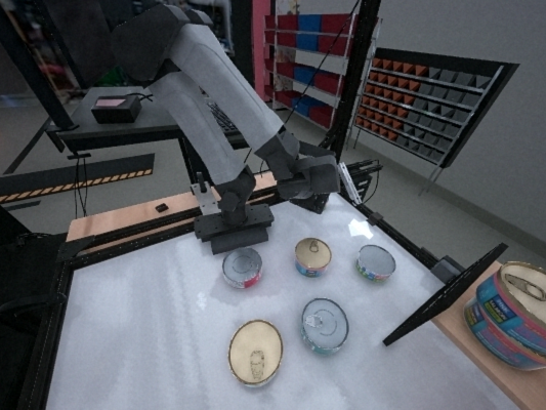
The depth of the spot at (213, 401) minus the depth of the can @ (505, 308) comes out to 4.4 in.
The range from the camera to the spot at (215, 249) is 19.0 in.
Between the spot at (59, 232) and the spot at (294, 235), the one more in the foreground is the spot at (294, 235).
